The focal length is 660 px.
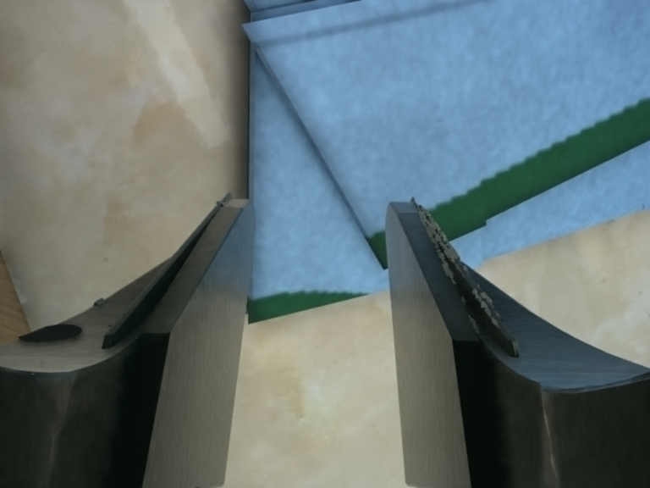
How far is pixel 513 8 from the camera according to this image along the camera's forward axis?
18.1 cm

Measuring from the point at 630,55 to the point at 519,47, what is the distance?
0.127ft

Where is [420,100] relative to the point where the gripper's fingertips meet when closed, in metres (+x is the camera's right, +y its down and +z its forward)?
(0.028, -0.028, 0.043)

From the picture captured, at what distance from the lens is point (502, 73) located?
188mm

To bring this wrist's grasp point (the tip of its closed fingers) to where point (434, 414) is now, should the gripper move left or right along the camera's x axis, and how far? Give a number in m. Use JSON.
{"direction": "right", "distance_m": 0.017}

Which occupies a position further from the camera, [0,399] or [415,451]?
[415,451]

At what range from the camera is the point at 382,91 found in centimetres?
18.3

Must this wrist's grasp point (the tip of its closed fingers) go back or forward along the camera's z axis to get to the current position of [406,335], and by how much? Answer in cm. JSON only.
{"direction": "back", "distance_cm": 2.3}

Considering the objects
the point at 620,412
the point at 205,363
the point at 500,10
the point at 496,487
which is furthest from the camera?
the point at 500,10

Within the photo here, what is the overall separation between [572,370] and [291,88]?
5.09 inches

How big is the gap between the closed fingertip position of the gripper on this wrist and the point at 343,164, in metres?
0.048

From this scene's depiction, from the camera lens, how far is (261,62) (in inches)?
6.96

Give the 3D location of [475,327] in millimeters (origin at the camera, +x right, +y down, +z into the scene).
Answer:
(19, 10, 82)

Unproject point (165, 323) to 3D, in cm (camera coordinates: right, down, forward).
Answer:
(-2.0, 1.0, 8.1)

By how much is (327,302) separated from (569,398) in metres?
0.169

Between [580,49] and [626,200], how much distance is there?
0.063 m

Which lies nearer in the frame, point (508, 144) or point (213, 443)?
point (213, 443)

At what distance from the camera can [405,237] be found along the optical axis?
119mm

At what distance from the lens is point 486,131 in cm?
19.5

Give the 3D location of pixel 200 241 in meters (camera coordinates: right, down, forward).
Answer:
(-0.021, -0.001, 0.113)

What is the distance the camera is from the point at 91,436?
6.2 cm

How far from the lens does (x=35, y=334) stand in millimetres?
76

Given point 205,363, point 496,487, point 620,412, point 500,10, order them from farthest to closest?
point 500,10
point 205,363
point 496,487
point 620,412

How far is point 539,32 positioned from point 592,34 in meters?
0.018

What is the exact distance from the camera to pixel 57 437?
0.177 feet

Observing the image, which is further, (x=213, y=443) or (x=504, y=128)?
(x=504, y=128)
